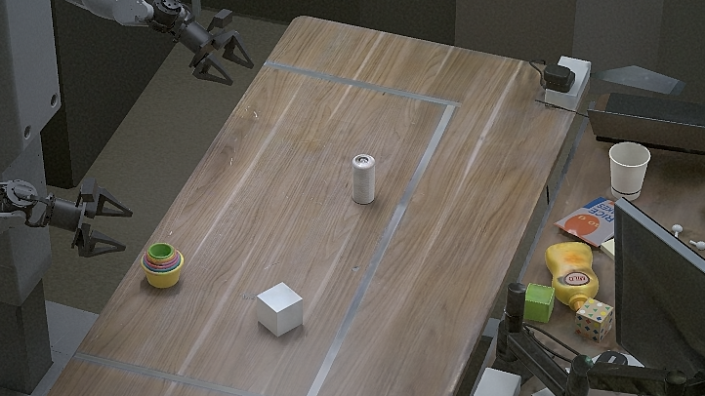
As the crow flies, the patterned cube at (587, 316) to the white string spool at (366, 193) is two feet.
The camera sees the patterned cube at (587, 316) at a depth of fourteen feet.
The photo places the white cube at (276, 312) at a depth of fourteen feet.
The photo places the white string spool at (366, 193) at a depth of fifteen feet.
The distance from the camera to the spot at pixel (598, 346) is fourteen feet.
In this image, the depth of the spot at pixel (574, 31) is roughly twenty feet.
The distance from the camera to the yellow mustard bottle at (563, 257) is fourteen feet.
